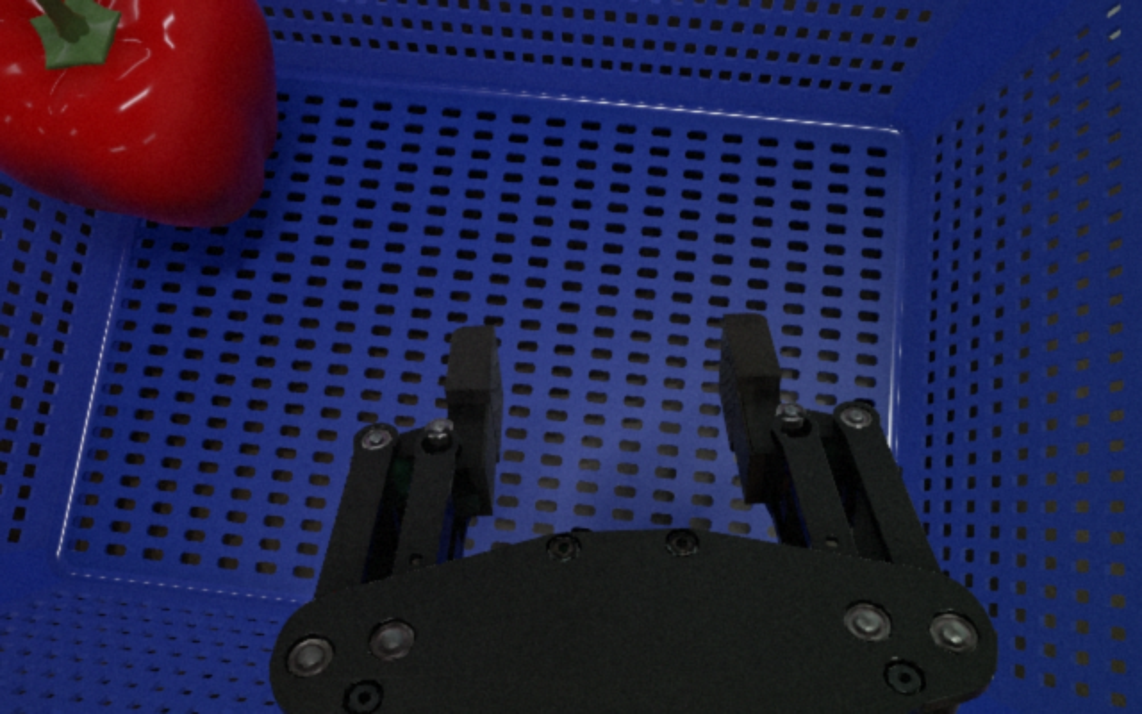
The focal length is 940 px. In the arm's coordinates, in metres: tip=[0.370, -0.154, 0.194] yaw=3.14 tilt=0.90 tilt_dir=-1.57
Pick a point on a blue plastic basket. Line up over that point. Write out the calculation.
Blue plastic basket: pixel (950, 77)
Spot straight below the gripper: (605, 450)
Offset right in the image ≈ 0.114 m
Offset up in the image ≈ 0.110 m
Image right, in the arm's axes = (cos(yaw), sin(yaw)) = (cos(3.14), sin(3.14)) = (-1.000, 0.002)
Image up, in the arm's axes = (-sin(yaw), cos(yaw)) = (-0.002, -1.000)
Move = offset right * image right + offset up * image up = 0.114 * (-1.000, 0.002) + 0.110 * (-0.002, -1.000) = (-0.114, -0.110) m
New position = tip + move = (0.370, -0.154) + (-0.114, -0.110) = (0.256, -0.264) m
Distance to move = sqrt((-0.114)^2 + (-0.110)^2) = 0.158 m
Lined up to begin with (within 0.02 m)? 0.158 >= 0.02, so no
